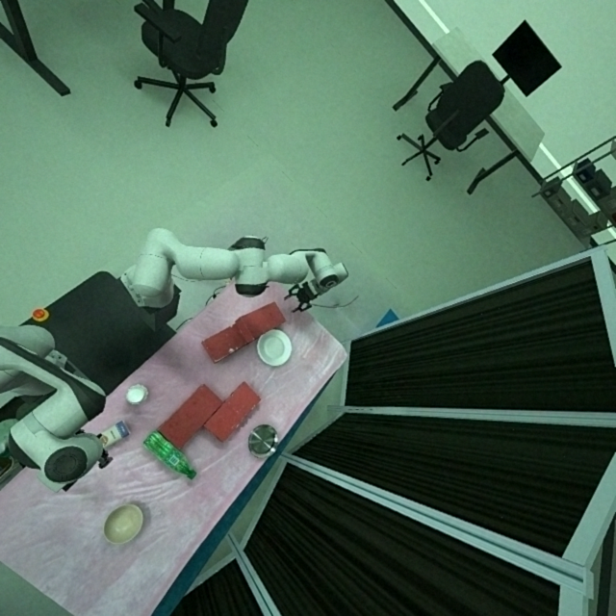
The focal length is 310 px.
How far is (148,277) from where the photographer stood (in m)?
1.016

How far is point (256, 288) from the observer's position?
108.9 centimetres

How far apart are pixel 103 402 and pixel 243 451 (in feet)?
2.529

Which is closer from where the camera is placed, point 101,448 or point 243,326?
point 101,448

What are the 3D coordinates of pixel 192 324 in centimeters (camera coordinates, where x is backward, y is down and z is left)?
(-140.9, 7.7, 52.4)

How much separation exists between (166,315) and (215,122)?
1873 mm

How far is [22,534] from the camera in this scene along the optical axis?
1.002 metres

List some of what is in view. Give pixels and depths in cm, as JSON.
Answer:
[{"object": "silver metal plate", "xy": [260, 440], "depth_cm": 139.0}, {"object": "red brick", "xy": [250, 329], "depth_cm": 138.3}, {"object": "bowl", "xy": [115, 533], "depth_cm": 108.1}, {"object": "green soda bottle", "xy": [158, 441], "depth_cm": 117.7}, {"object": "white plate", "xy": [275, 342], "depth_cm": 154.8}]

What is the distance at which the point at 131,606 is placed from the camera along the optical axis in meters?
1.061

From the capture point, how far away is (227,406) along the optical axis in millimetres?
1323

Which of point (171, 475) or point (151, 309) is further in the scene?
point (151, 309)

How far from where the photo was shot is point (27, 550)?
997 millimetres

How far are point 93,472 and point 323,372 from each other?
3.367 ft

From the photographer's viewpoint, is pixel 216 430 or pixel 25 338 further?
pixel 216 430

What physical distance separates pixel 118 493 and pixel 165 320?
77.9 centimetres

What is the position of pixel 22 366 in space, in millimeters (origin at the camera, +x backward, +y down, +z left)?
(-628, 118, 580)

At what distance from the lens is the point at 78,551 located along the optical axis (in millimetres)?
1045

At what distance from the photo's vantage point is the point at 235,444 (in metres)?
1.343
